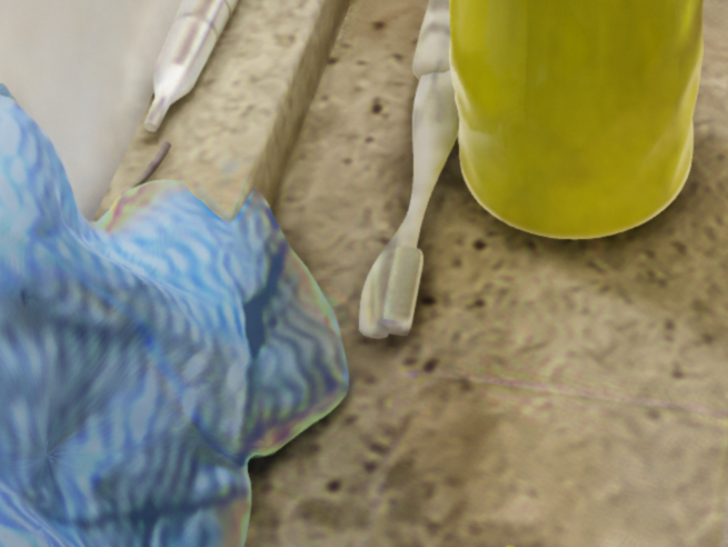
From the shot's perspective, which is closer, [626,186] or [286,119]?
[626,186]

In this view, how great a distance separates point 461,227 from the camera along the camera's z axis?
414 millimetres

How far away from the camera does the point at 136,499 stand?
337 millimetres

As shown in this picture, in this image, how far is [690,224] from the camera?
40.5 centimetres

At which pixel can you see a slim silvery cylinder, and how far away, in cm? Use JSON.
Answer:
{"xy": [192, 28], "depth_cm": 42.8}

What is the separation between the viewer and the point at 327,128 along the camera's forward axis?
1.461ft

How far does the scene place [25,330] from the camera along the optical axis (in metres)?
0.314

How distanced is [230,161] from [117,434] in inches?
4.05

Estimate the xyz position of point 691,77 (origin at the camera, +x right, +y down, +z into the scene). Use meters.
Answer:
(0.083, -0.049, 0.370)

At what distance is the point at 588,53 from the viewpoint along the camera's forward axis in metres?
0.347

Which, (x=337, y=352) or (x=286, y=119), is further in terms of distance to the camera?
(x=286, y=119)

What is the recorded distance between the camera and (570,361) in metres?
0.380

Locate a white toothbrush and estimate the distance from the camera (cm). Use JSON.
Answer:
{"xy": [396, 291], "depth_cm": 38.7}

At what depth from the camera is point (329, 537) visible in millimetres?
354

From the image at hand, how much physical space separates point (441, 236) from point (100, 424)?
0.407 feet

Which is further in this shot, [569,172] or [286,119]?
[286,119]

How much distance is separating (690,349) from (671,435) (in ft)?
0.089

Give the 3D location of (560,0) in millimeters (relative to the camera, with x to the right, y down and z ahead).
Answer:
(45, -63, 337)

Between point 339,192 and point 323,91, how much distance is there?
44mm
